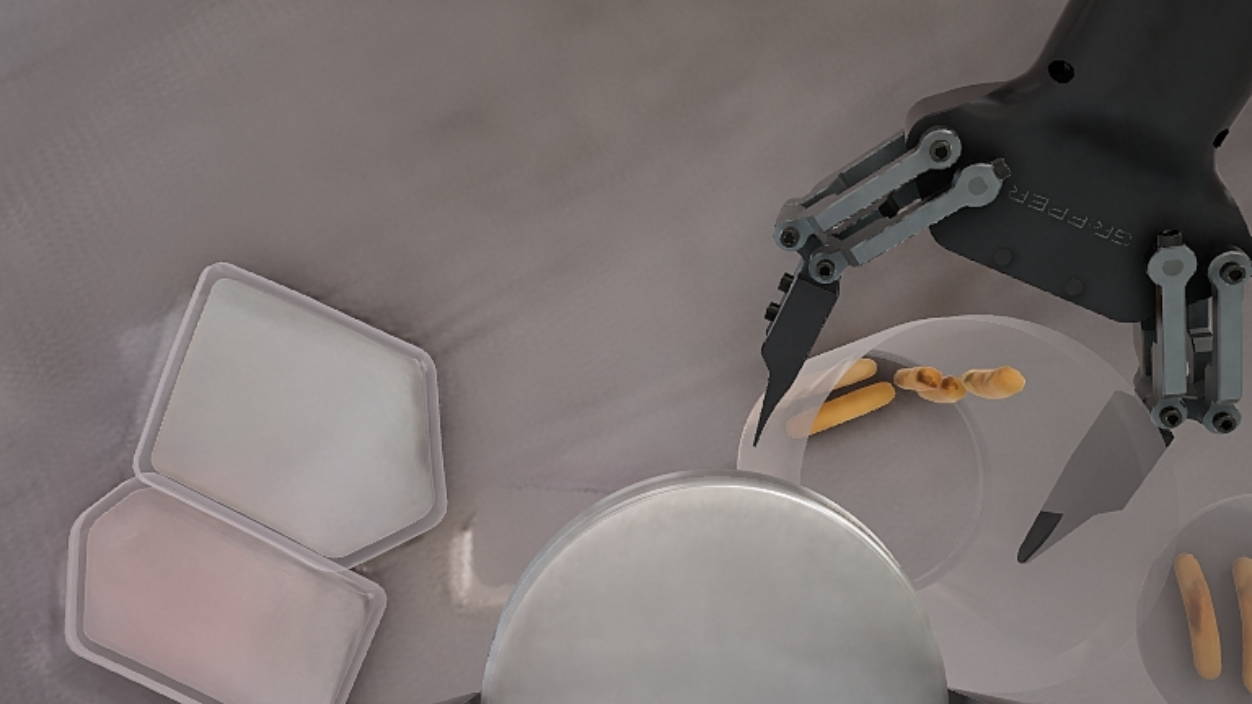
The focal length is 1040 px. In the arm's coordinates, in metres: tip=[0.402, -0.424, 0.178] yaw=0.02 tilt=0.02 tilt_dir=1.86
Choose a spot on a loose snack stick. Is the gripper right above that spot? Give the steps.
Loose snack stick: at (874, 393)
Where the gripper would land: (684, 575)
Error right in the image ≈ 0.067 m
Error up in the image ≈ 0.066 m
Image right, in the arm's axes = (cos(yaw), sin(yaw)) = (cos(0.02), sin(0.02)) = (1.000, 0.020)
Image up, in the arm's axes = (-sin(yaw), cos(yaw)) = (-0.020, 1.000)
Move = error right × image right + error up × image up = 0.067 × (1.000, 0.020) + 0.066 × (-0.020, 1.000) = (0.066, 0.067) m
Goal = tip + move = (0.402, -0.424) + (0.066, 0.067) = (0.468, -0.357) m
Distance to move = √(0.066² + 0.067²) = 0.094 m
Lined up (within 0.02 m)? 0.094 ≥ 0.02, so no
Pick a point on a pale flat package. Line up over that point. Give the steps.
Pale flat package: at (356, 429)
Where the gripper would land: (684, 575)
Error right in the image ≈ -0.116 m
Error up in the image ≈ 0.055 m
Image right, in the arm's axes = (cos(yaw), sin(yaw)) = (cos(0.02), sin(0.02)) = (1.000, 0.020)
Image up, in the arm's axes = (-sin(yaw), cos(yaw)) = (-0.020, 1.000)
Move = error right × image right + error up × image up = -0.116 × (1.000, 0.020) + 0.055 × (-0.020, 1.000) = (-0.117, 0.053) m
Goal = tip + move = (0.402, -0.424) + (-0.117, 0.053) = (0.285, -0.371) m
Distance to move = √((-0.117)² + 0.053²) = 0.128 m
Lined up before the move (within 0.02 m)? 0.128 ≥ 0.02, so no
